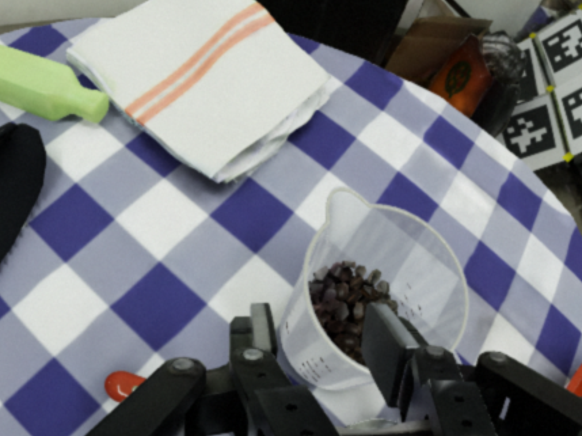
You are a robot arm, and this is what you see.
**Question:** At what distance from the camera does the green toy bottle @ (x=8, y=72) appear? Answer in a sentence.
**Answer:** Along the camera's viewing axis, the green toy bottle @ (x=8, y=72) is 28.0 cm out.

**Question:** Say which is more distant from the camera: the clear plastic measuring cup @ (x=394, y=242) or the point at (x=577, y=114). Answer in a sentence.
**Answer:** Measured from the camera, the farther of the clear plastic measuring cup @ (x=394, y=242) and the point at (x=577, y=114) is the point at (x=577, y=114).

**Question:** Relative to the camera, is the point at (x=143, y=307) farther off than the white towel @ (x=196, y=61)? True or false?
**Answer:** False

**Question:** Next, the distance between the green toy bottle @ (x=8, y=72) and the clear plastic measuring cup @ (x=394, y=242). Answer in a sentence.
**Answer:** The green toy bottle @ (x=8, y=72) and the clear plastic measuring cup @ (x=394, y=242) sit about 28.4 cm from each other.

